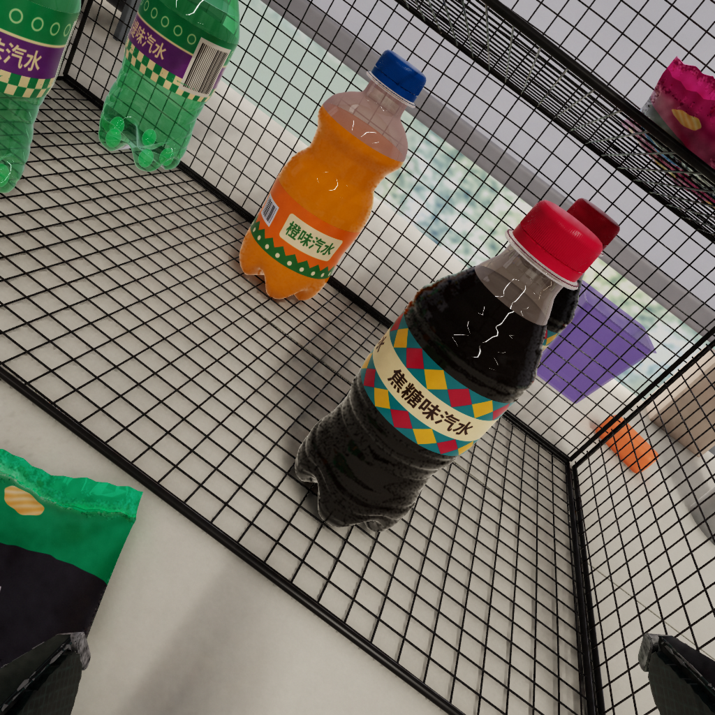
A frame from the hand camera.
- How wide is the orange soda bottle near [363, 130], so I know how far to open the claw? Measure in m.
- The orange soda bottle near [363, 130]: about 0.057 metres.
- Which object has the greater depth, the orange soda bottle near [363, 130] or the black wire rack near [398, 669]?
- The orange soda bottle, I'd say.
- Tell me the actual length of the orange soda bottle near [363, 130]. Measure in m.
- around 0.135 metres
